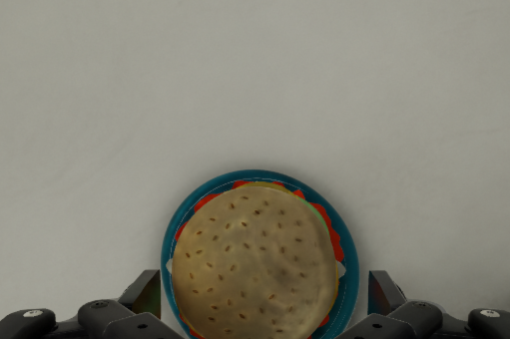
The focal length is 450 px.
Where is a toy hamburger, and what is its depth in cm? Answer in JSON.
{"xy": [274, 259], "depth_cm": 16.3}
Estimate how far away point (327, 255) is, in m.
0.171
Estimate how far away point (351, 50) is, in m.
0.254
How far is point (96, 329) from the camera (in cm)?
12.3
